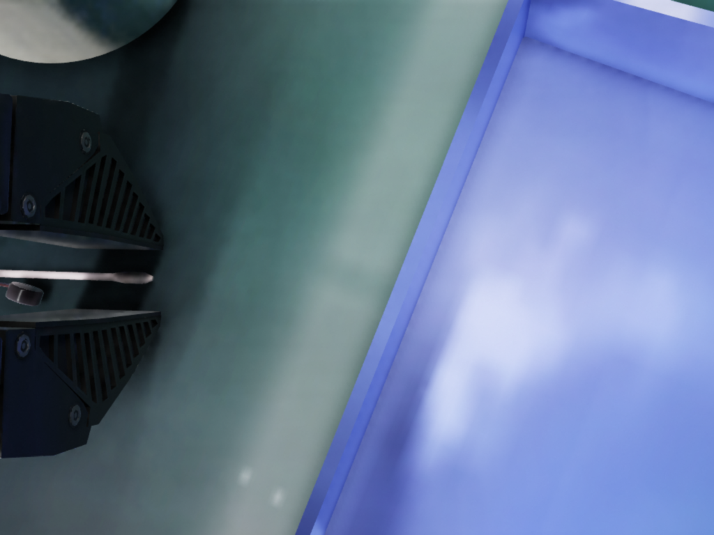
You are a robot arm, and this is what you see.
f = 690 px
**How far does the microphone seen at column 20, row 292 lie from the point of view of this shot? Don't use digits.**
One hundred ninety-eight millimetres

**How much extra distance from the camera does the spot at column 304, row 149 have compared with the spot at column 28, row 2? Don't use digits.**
Thirty-eight millimetres

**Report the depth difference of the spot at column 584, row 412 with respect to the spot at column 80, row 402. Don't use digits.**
Thirty-one millimetres

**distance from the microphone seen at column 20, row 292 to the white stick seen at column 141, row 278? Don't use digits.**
Thirty-four millimetres

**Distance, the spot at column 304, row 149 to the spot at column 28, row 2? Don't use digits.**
Seventy-eight millimetres

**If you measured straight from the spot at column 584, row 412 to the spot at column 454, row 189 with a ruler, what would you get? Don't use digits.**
Seventy-one millimetres

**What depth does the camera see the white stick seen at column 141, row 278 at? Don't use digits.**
Two hundred one millimetres

